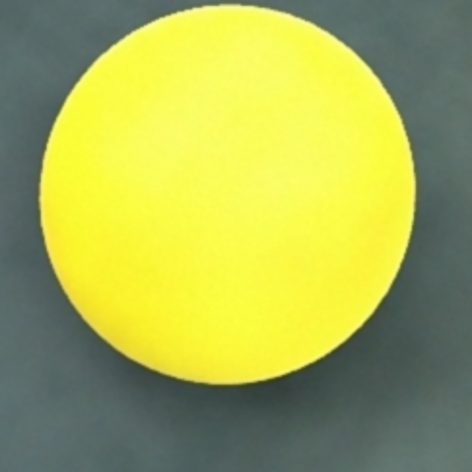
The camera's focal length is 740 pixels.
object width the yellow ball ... 45 millimeters.
